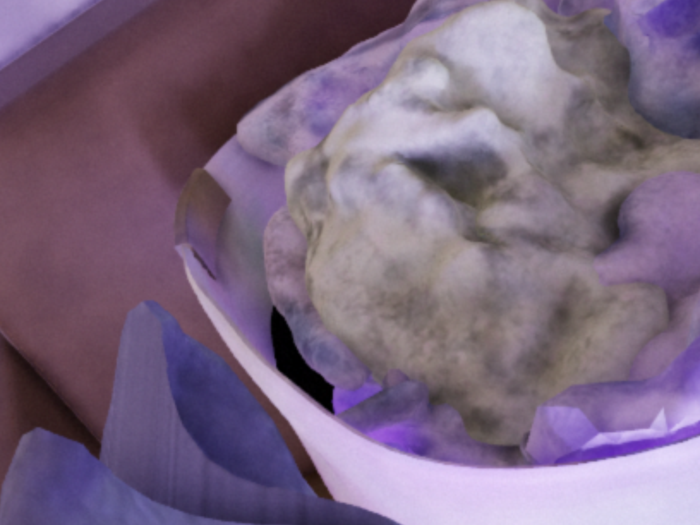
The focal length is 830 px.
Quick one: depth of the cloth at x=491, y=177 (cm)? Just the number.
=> 43.1
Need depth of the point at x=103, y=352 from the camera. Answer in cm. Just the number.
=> 70.8
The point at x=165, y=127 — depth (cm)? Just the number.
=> 67.0
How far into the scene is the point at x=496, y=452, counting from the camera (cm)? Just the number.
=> 41.6
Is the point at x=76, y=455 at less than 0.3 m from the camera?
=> Yes.
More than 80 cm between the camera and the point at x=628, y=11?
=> No.
